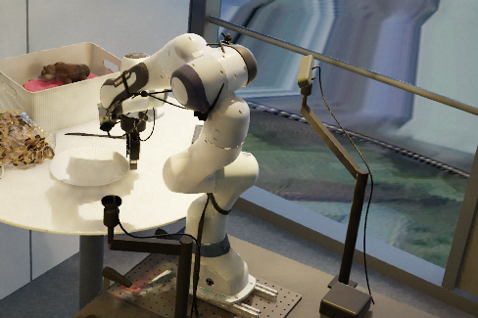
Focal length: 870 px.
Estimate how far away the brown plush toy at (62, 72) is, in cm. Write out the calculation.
True span ≈ 15.2 cm
Edges: (42, 71), (88, 75)
Span in the image = √((88 - 42)² + (75 - 71)²) = 46 px
Depth = focal length · true span / span in the image = 870 · 15.2 / 46 = 287.5 cm
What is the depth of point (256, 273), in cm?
256.4
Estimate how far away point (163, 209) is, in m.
2.42
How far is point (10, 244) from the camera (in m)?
3.55
